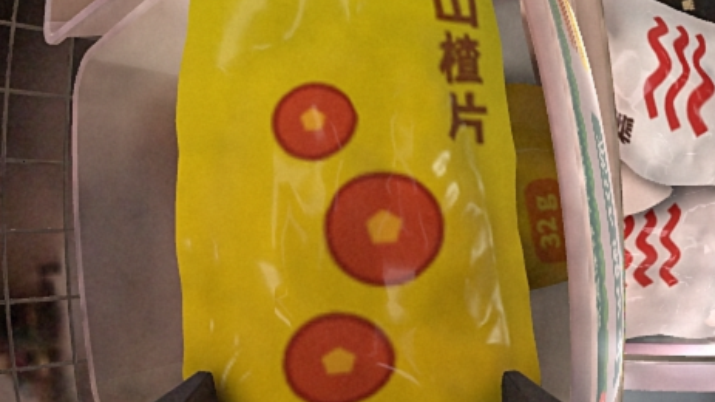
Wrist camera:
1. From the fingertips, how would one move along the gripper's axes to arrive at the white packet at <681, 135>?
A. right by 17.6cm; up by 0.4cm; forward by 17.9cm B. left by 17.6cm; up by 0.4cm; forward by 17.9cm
A. right by 17.6cm; up by 0.4cm; forward by 17.9cm
